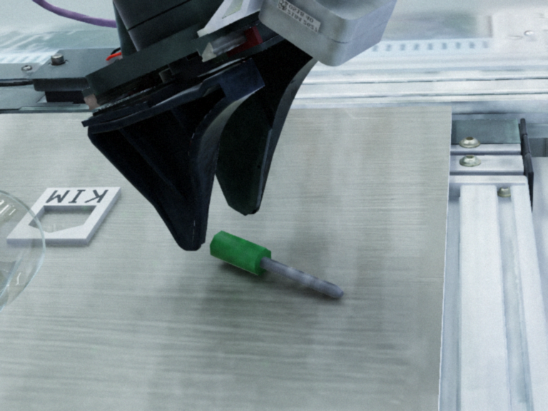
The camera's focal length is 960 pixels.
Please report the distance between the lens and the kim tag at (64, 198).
Approx. 585 millimetres.
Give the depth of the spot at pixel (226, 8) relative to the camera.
Approx. 383 millimetres.
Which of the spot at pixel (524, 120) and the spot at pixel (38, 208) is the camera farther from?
The spot at pixel (524, 120).
